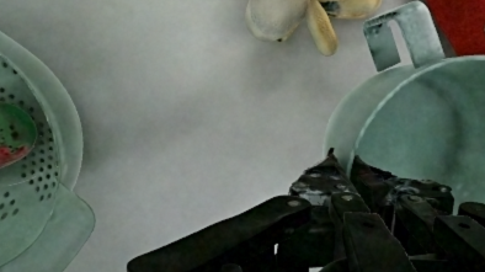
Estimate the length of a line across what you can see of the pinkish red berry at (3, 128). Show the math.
Real size ~ 5.3 cm
Edge pixels: (3, 102), (3, 167)
Size in the image = 167 - 102 = 65 px
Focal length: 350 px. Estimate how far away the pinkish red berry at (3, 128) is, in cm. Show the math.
Distance = focal length * real size / size in the image = 350 * 5.3 / 65 = 28.5 cm
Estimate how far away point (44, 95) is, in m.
0.223
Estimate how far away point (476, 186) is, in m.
0.248
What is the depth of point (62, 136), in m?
0.228
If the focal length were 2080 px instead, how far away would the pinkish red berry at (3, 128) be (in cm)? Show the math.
Distance = focal length * real size / size in the image = 2080 * 5.3 / 65 = 169.6 cm
